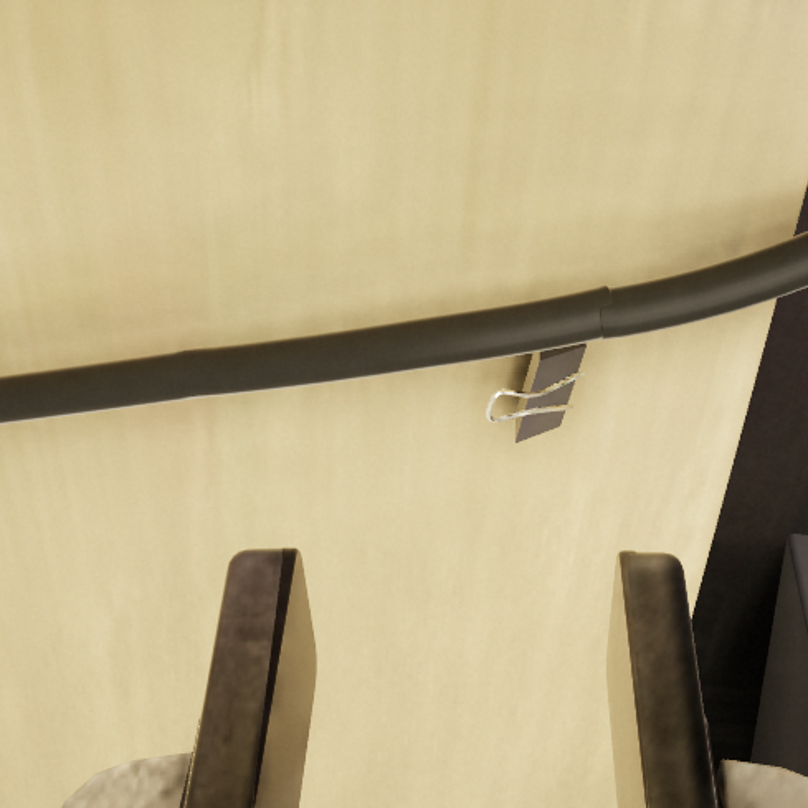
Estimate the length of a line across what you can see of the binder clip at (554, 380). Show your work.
Physical size: about 1.8 cm
Edge pixels: (515, 420), (584, 351)
Size in pixels = sqrt((584 - 515)^2 + (420 - 351)^2) = 98 px
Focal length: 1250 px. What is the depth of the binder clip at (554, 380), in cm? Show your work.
Depth = focal length * physical size / size in pixels = 1250 * 1.8 / 98 = 23.0 cm
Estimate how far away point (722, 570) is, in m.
1.417
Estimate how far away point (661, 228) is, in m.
0.206
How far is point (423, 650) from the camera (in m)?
0.280
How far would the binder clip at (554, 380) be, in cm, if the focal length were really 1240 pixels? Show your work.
Depth = focal length * physical size / size in pixels = 1240 * 1.8 / 98 = 22.8 cm
